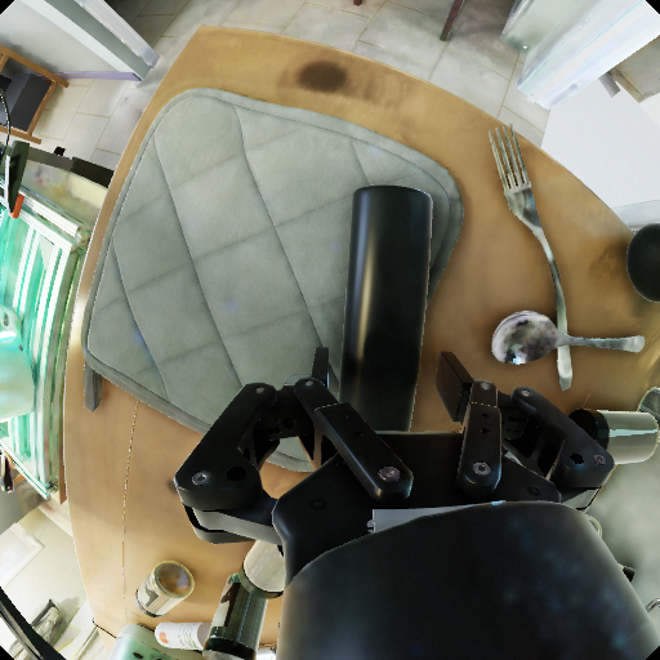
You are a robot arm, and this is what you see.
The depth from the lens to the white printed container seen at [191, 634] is 0.225m.
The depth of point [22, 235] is 0.308m.
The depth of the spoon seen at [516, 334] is 0.177m.
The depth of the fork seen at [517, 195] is 0.159m.
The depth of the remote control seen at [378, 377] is 0.156m.
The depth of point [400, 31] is 0.846m.
